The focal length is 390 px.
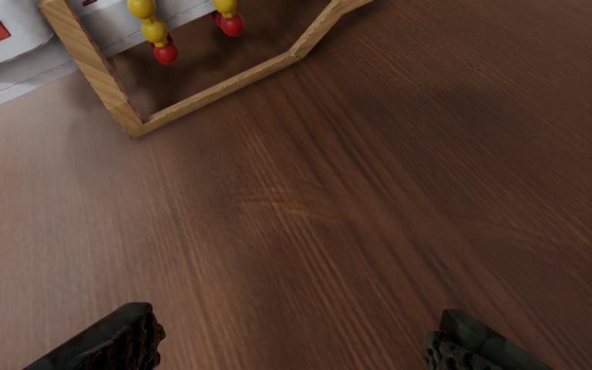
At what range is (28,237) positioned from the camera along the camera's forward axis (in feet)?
0.64

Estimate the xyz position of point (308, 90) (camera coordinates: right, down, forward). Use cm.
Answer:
(0.7, -5.3, 22.1)

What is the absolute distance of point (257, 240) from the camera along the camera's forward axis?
0.556 ft

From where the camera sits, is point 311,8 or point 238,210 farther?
point 311,8

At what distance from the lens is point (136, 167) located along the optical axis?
210 millimetres

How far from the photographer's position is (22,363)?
0.512 feet

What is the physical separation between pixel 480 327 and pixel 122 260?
15.0 cm

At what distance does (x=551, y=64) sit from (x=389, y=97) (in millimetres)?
81

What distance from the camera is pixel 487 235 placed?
15.2 cm

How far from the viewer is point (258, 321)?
149mm

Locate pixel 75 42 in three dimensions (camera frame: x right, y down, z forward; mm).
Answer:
(-104, -67, 185)

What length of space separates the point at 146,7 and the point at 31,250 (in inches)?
5.09

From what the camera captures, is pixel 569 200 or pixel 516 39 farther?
pixel 516 39

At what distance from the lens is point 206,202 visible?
0.19 m

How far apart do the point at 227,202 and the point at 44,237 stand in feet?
0.31

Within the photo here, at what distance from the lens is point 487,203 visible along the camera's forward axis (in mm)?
160

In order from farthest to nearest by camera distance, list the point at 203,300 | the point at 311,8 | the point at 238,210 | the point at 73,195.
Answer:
the point at 311,8
the point at 73,195
the point at 238,210
the point at 203,300
